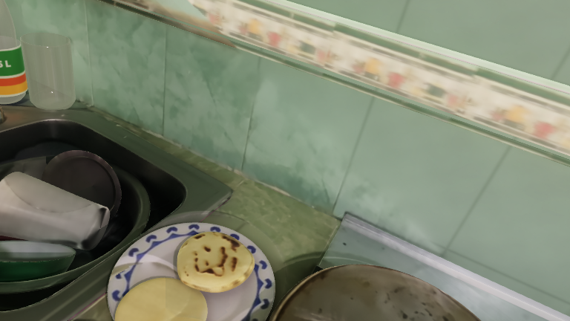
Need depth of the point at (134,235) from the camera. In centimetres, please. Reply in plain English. Looks like 61.8 cm.
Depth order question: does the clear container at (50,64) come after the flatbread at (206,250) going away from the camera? Yes
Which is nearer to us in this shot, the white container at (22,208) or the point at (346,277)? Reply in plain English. The point at (346,277) is nearer the lens.
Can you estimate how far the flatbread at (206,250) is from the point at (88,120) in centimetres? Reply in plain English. Roughly 46.4 cm in a straight line.
